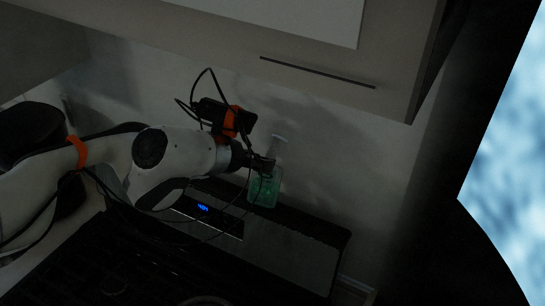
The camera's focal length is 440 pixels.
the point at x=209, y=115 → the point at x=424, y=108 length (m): 0.41
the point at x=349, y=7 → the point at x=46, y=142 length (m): 1.06
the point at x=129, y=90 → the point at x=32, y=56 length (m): 0.25
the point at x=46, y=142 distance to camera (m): 1.22
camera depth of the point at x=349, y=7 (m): 0.44
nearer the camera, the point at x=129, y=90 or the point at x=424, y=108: point at x=424, y=108
